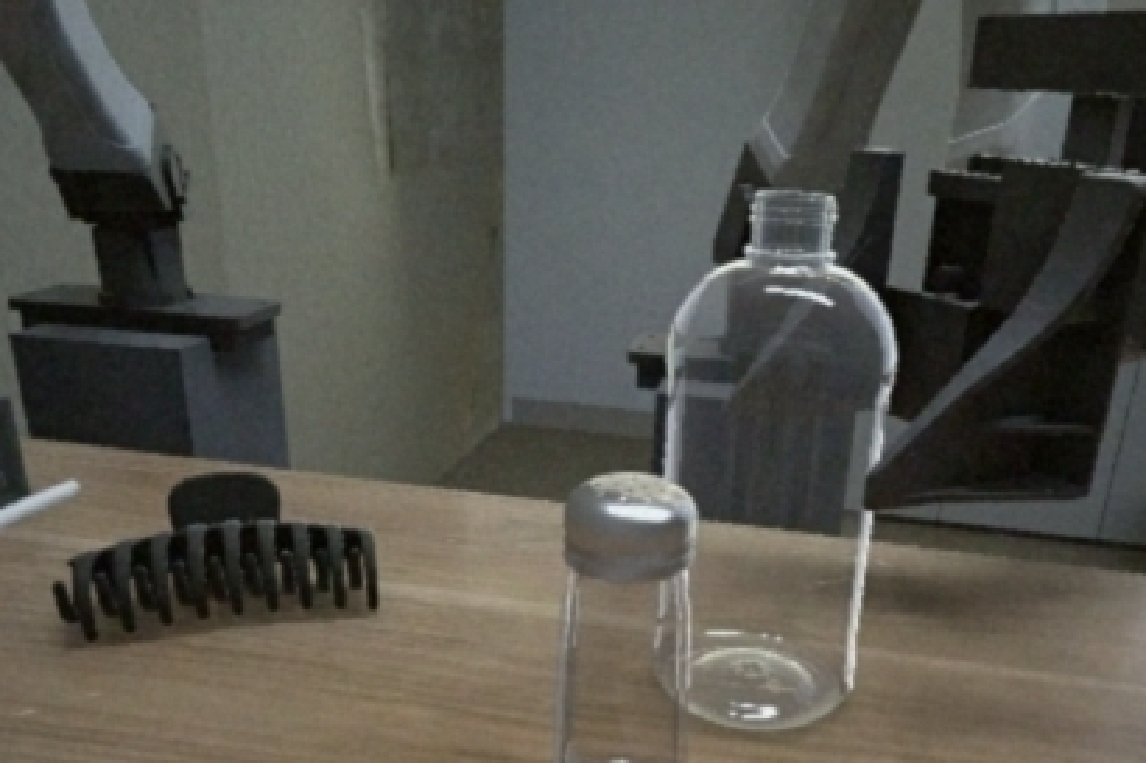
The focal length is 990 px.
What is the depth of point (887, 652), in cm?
38.0
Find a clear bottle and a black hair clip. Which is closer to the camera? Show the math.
Clear bottle: at (764, 440), depth: about 28.5 cm
Black hair clip: at (205, 535), depth: about 38.3 cm
Depths: 28.5 < 38.3
Closer: clear bottle
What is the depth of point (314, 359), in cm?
205.8
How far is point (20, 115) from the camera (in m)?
1.267
